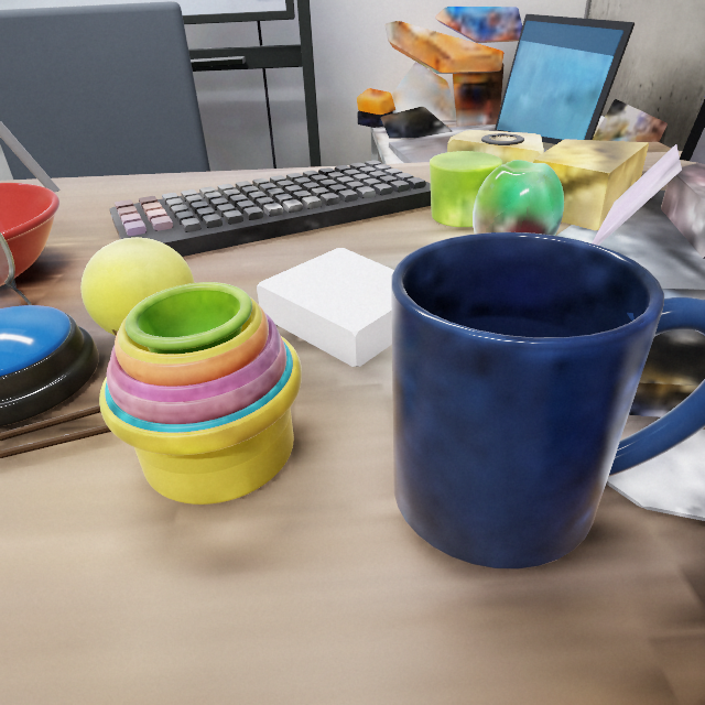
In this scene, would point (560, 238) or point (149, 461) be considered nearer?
point (560, 238)

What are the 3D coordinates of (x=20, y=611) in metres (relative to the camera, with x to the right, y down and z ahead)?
(-0.119, 0.093, 0.197)

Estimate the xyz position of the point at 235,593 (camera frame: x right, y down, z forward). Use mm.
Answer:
(-43, 88, 200)

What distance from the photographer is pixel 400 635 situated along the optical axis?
0.607 ft

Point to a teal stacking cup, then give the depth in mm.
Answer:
(140, 422), 208 mm

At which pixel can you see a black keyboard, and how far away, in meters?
(191,210), 0.508 meters

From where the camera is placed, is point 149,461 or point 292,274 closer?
point 149,461

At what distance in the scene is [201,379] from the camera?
0.204m

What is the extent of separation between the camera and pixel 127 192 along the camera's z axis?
2.023ft

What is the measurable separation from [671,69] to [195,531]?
1.350 metres

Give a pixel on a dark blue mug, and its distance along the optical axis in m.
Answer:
(531, 316), 0.218 m

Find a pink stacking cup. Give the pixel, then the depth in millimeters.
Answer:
(163, 412), 203 millimeters

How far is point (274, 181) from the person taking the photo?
0.557m

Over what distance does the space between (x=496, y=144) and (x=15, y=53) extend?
1004mm

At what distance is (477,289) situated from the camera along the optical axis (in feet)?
0.705

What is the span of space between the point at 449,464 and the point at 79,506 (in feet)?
0.538

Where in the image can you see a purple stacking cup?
(227, 383)

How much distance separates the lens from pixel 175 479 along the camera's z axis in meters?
0.226

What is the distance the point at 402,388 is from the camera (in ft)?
0.597

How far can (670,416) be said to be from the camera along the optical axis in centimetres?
20.1

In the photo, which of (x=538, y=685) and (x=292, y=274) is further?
(x=292, y=274)

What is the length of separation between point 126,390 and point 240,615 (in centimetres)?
9.2
